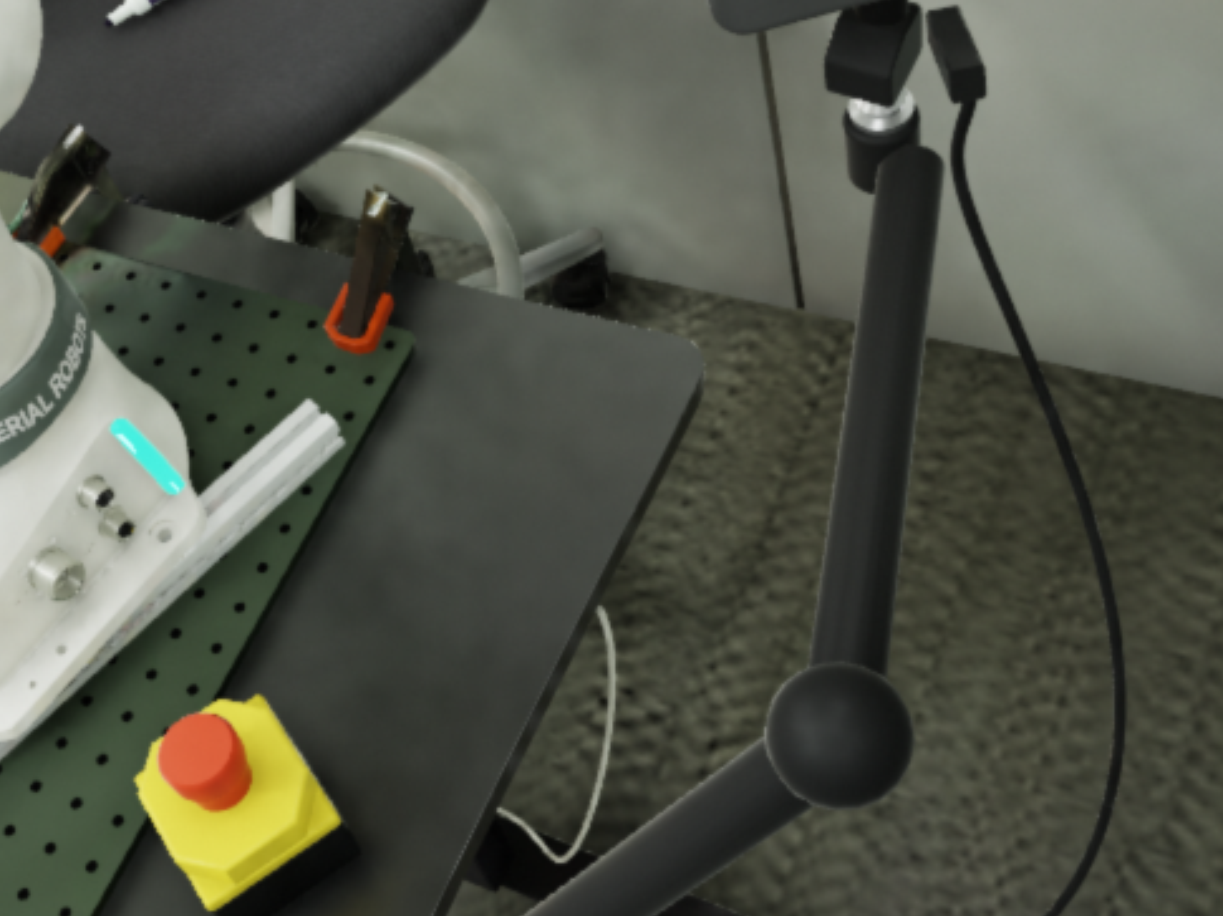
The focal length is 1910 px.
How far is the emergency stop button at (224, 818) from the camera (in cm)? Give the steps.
Actual size ~ 7.2 cm
Endpoints: (171, 854), (307, 764)
Size in the image = sqrt((307 - 171)**2 + (854 - 764)**2) = 163 px
Distance from the camera = focal length * actual size / size in the image = 1910 * 7.2 / 163 = 84.4 cm
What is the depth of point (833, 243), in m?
1.927
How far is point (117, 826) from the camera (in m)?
0.937
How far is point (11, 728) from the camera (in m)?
0.948
